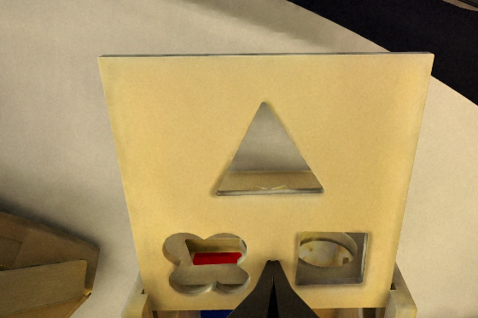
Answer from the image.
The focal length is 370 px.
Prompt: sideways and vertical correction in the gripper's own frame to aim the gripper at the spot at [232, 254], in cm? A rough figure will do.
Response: 3 cm to the left, 3 cm down.

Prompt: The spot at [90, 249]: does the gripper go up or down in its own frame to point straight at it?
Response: Down.

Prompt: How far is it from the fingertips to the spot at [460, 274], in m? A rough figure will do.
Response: Approx. 0.26 m.

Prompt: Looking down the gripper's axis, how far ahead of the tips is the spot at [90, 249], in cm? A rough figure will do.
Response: Approx. 14 cm.

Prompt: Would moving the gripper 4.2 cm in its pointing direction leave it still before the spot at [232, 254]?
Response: Yes.

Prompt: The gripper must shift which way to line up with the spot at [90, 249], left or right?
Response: Left.

